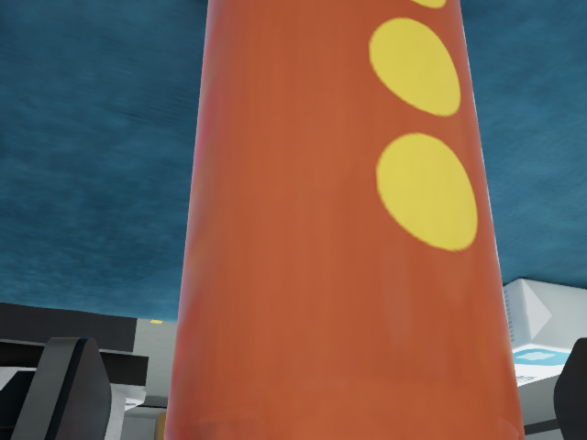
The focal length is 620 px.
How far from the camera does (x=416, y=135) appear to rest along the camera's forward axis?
101 millimetres

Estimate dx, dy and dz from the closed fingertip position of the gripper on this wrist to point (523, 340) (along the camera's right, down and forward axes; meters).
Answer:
(0.122, 0.045, 0.233)

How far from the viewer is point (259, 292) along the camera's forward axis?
90 millimetres

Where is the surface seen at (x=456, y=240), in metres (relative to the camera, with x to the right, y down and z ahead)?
(0.025, 0.003, 0.096)

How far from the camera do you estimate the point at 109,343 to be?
1.745 ft

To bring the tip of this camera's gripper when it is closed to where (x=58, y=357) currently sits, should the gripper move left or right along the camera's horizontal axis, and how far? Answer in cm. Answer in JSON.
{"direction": "left", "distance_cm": 4.6}

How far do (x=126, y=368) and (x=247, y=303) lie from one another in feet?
1.581

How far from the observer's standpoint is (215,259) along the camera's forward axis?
9.9 cm

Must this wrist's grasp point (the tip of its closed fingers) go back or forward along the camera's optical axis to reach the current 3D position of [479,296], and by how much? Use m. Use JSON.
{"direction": "back", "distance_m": 0.025}

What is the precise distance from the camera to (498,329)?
3.76 inches

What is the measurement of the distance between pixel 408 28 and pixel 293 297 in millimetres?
55

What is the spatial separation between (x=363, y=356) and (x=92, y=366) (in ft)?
0.171

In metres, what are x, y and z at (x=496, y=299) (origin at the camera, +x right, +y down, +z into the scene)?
(0.032, 0.013, 0.099)

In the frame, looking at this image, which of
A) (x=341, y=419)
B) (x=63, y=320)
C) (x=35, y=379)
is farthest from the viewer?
(x=63, y=320)

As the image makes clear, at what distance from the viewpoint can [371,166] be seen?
0.096 metres

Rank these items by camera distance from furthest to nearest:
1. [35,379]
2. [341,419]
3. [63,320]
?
[63,320]
[35,379]
[341,419]

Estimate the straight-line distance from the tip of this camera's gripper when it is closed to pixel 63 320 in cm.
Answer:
45.8

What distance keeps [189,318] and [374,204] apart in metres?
0.035

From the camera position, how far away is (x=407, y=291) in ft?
0.288

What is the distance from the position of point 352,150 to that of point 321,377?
3.5 cm

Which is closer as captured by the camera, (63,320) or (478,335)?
(478,335)

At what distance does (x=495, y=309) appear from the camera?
97 millimetres

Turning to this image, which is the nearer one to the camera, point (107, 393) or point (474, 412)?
point (474, 412)

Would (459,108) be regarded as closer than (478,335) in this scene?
No

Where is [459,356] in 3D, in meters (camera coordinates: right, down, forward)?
(0.023, 0.019, 0.086)

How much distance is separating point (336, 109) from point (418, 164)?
1.6cm

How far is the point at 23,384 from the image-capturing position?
10.4 centimetres
